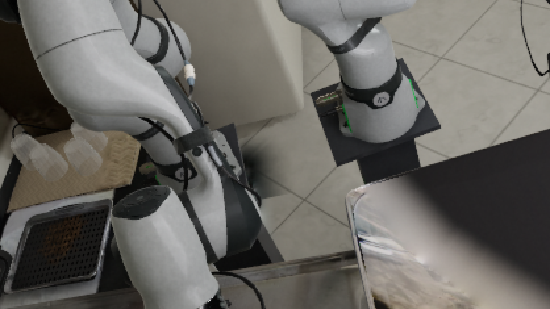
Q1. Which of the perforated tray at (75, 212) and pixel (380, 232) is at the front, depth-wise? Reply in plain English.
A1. From the camera's viewpoint, the closer of the perforated tray at (75, 212) and pixel (380, 232) is pixel (380, 232).

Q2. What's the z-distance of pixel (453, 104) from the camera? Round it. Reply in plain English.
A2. Pixel (453, 104) sits 8 ft from the camera.

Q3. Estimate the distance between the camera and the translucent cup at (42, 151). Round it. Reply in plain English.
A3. The estimated depth of the translucent cup at (42, 151) from the camera is 6 ft.

